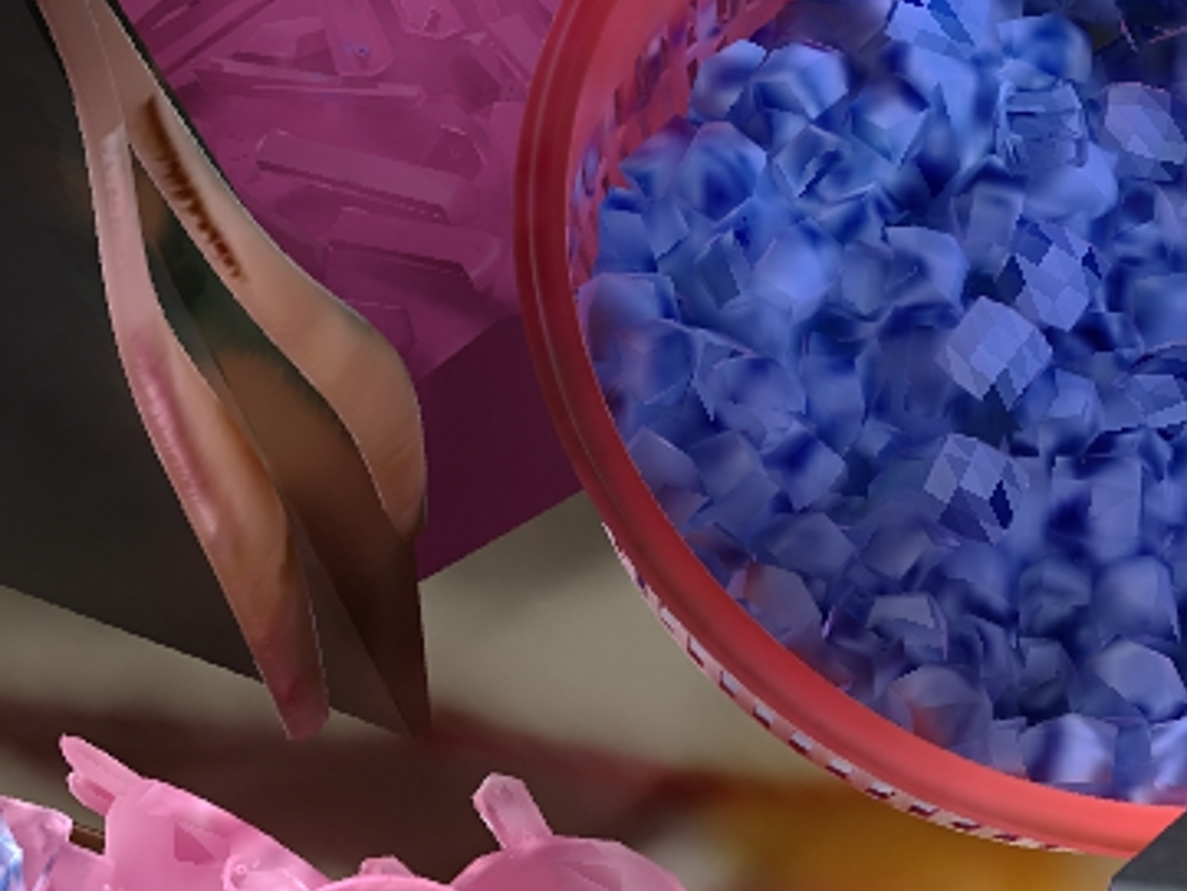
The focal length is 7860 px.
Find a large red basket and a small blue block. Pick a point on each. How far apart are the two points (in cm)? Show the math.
Large red basket: at (567, 83), depth ~ 142.9 cm
Small blue block: at (988, 337), depth ~ 145.3 cm
Difference across the image ~ 8.9 cm
Depth difference = 145.3 - 142.9 = 2.4 cm
Distance = sqrt(difference across the image**2 + depth difference**2) = sqrt(8.9**2 + 2.4**2) = 9.2 cm
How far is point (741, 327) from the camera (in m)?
1.468
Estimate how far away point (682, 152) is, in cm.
147.5
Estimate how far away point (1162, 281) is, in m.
1.482
